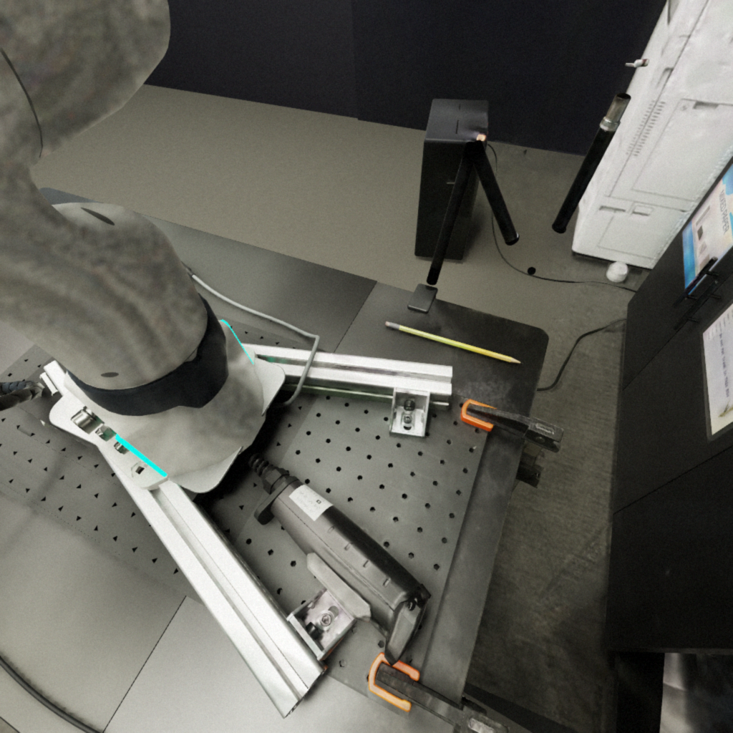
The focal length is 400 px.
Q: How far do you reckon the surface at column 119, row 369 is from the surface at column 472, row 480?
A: 0.341 m
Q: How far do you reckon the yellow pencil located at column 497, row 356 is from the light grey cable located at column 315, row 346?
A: 0.238 m
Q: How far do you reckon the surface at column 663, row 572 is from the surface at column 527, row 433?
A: 0.614 m
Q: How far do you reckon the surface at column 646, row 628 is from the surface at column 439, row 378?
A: 0.727 m
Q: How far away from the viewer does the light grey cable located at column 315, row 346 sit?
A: 0.470 m
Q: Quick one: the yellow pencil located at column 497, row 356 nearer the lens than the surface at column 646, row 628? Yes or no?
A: yes
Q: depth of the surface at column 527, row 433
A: 0.426 m
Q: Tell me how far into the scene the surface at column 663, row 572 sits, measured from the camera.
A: 0.765 m
